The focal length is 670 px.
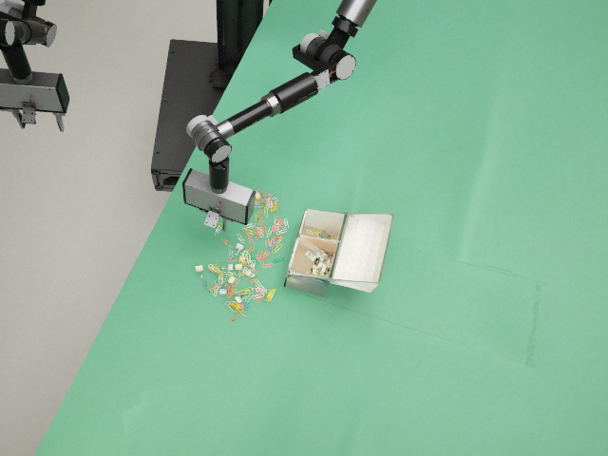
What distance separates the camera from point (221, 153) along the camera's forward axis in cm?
132.2

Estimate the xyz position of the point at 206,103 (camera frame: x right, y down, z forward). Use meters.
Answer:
(-0.325, -0.417, 2.224)

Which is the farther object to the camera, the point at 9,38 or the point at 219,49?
the point at 219,49

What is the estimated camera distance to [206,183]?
1.440 metres

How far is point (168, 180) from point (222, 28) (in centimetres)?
51.8

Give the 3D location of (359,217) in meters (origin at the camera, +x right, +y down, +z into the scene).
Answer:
(0.129, -0.025, 1.546)

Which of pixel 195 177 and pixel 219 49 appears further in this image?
pixel 219 49

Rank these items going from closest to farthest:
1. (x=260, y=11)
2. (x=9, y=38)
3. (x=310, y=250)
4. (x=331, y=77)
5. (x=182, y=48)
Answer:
(x=9, y=38)
(x=331, y=77)
(x=310, y=250)
(x=260, y=11)
(x=182, y=48)

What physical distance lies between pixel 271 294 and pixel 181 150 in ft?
2.542

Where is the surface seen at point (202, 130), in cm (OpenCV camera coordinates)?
(-20.0, -19.2, 131.4)

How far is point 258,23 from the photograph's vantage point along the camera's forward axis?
6.664ft

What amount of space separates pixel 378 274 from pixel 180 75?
3.872 feet

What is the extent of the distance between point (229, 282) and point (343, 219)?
303 millimetres

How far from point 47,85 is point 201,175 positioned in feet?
1.235

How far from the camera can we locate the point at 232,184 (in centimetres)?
144.6

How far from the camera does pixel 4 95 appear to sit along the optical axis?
1.436m

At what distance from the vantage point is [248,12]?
2.041 metres

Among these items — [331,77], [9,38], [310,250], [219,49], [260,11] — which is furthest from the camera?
[219,49]

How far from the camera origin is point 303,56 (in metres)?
1.488

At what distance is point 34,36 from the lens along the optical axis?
1.487 metres

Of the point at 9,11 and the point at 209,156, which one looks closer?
the point at 209,156

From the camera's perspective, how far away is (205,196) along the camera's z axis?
144.6cm

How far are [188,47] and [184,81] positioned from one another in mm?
147
